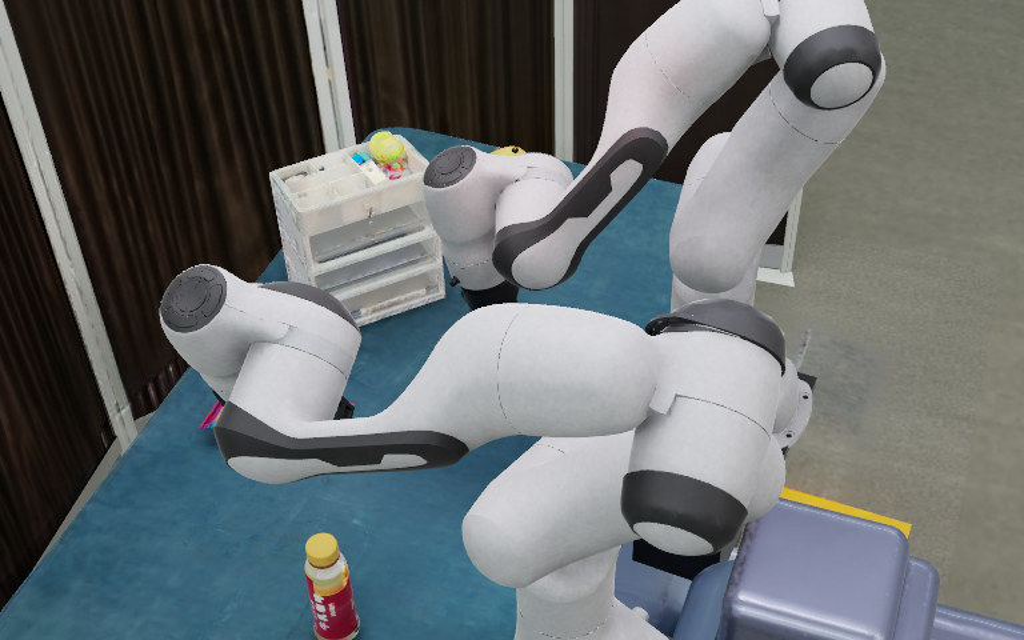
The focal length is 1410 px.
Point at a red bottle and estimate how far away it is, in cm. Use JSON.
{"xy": [326, 584], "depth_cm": 166.5}
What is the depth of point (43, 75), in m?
2.365
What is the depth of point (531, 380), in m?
1.125
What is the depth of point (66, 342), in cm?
265.2
